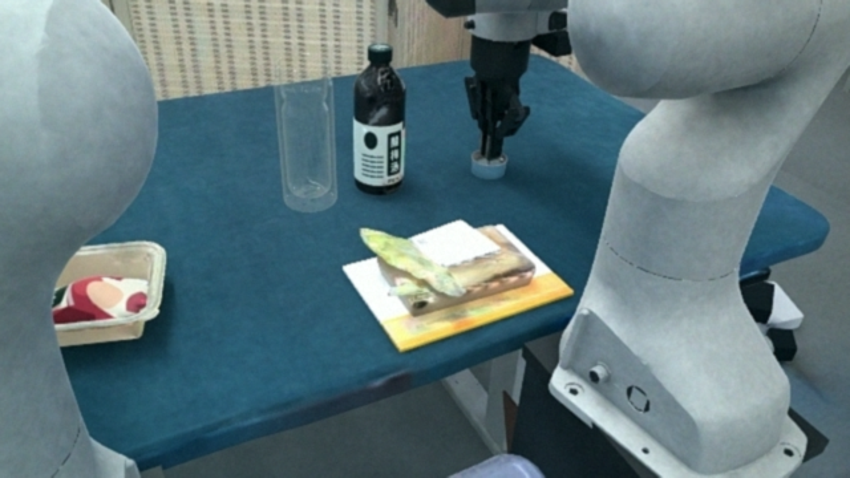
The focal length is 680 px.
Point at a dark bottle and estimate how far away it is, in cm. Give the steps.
Pixel: (383, 85)
Endpoints: (379, 63), (379, 195)
Size in the image = 195 - 63 = 132 px
True size ≈ 16.8 cm
Depth = focal length × true size / size in the image = 680 × 16.8 / 132 = 86.5 cm
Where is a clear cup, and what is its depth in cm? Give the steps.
Pixel: (292, 77)
Endpoints: (301, 53), (309, 212)
Size in the image = √((309 - 301)² + (212 - 53)²) = 159 px
True size ≈ 19.0 cm
Depth = focal length × true size / size in the image = 680 × 19.0 / 159 = 81.3 cm
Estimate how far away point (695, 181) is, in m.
0.472
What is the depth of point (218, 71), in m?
1.286
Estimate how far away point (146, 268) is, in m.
0.706
